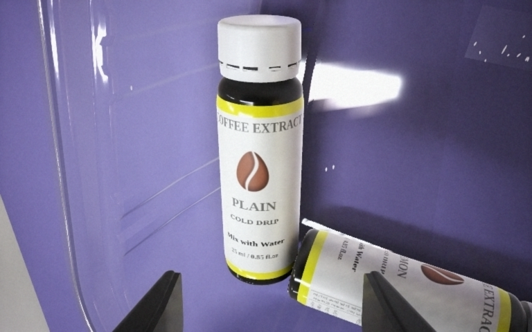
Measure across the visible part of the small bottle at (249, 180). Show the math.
Real size ~ 2.3 cm
Edges: (221, 180), (301, 180)
Apparent size = 301 - 221 = 80 px
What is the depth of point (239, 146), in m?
0.119
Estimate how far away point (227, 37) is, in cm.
10.9
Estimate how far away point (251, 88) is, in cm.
11.3
